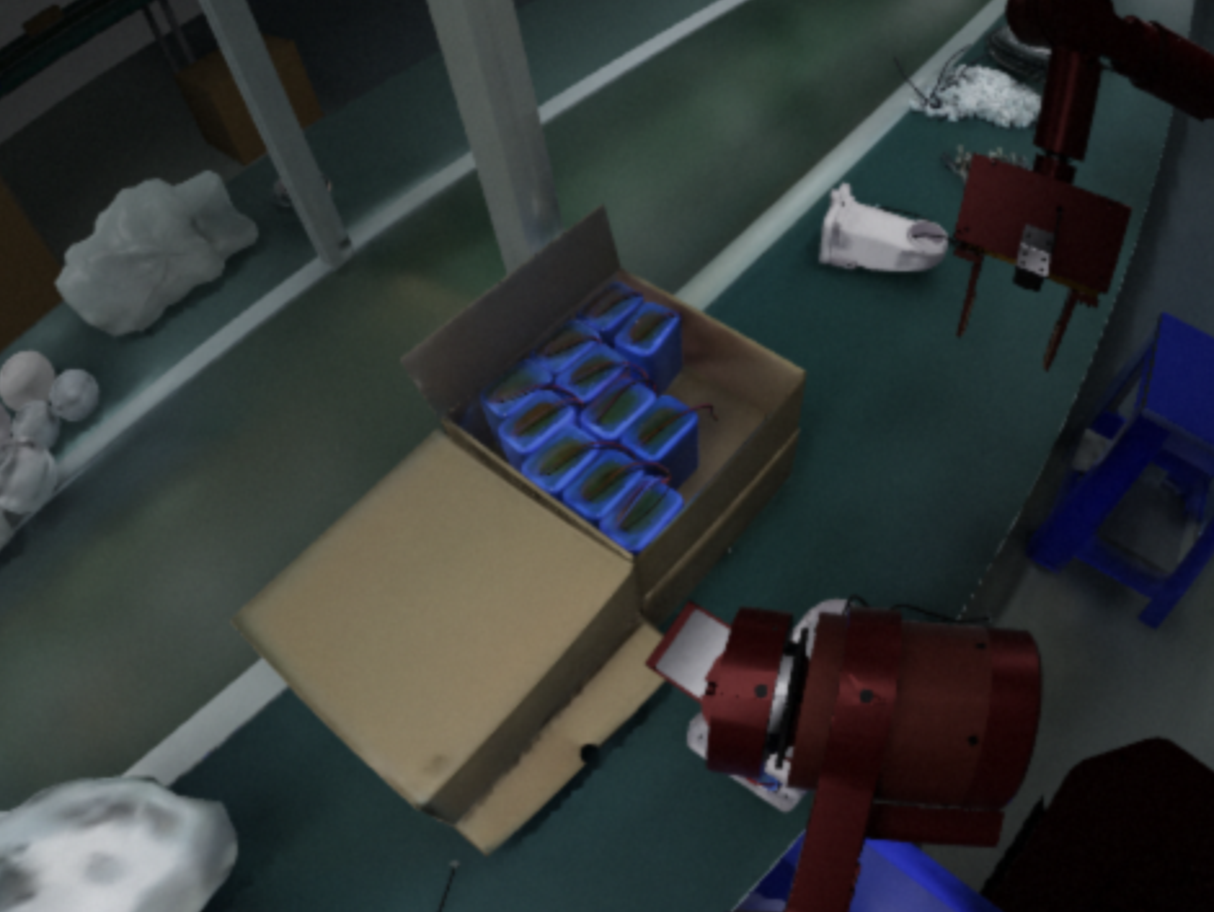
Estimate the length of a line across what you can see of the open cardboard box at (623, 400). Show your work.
Physical size: about 24.8 cm
Edges: (491, 289), (738, 497)
Size in pixels = sqrt((738 - 491)^2 + (497 - 289)^2) = 323 px
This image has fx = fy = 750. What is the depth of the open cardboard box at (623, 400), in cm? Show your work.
Distance = focal length * physical size / size in pixels = 750 * 24.8 / 323 = 57.6 cm
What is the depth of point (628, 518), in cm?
50.5
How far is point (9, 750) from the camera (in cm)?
61.8
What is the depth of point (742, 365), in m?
0.600
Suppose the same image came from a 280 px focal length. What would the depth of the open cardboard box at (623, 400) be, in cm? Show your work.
Distance = focal length * physical size / size in pixels = 280 * 24.8 / 323 = 21.5 cm
